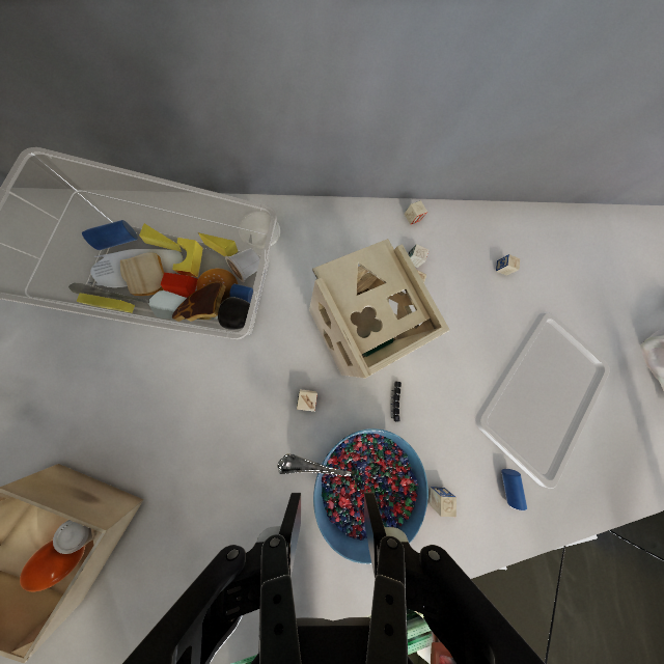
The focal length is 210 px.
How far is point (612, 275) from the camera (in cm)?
55.5
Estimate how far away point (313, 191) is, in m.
0.44
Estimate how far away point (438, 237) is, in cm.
48.4
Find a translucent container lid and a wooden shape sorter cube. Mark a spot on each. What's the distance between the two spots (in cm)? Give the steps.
Translucent container lid: at (555, 387), depth ≈ 45.8 cm
Wooden shape sorter cube: at (347, 304), depth ≈ 27.7 cm
Offset in the image plane ≈ 50.5 cm
Depth offset = 45.8 - 27.7 = 18.1 cm
Total distance = √(offset in the image plane² + depth offset²) = √(50.5² + 18.1²) = 53.6 cm
